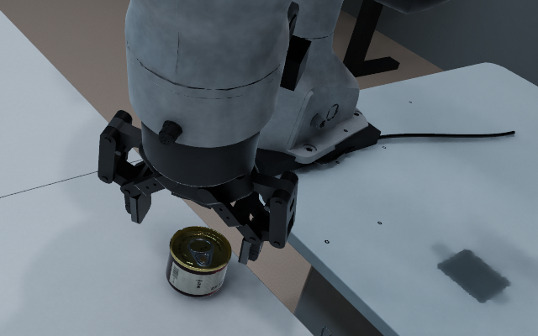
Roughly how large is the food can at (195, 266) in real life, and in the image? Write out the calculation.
Physical span ≈ 6.2 cm
Endpoints: (188, 296), (205, 227)
Span in the image = √((205 - 188)² + (296 - 227)²) = 71 px
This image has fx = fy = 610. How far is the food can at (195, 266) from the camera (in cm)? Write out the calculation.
Depth = focal length · physical span / span in the image = 610 · 6.2 / 71 = 53.3 cm
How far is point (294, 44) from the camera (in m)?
0.405
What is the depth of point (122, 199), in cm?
60.0
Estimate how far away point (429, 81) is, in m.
1.034
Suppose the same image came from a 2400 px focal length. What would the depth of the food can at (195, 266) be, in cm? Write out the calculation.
Depth = focal length · physical span / span in the image = 2400 · 6.2 / 71 = 209.6 cm
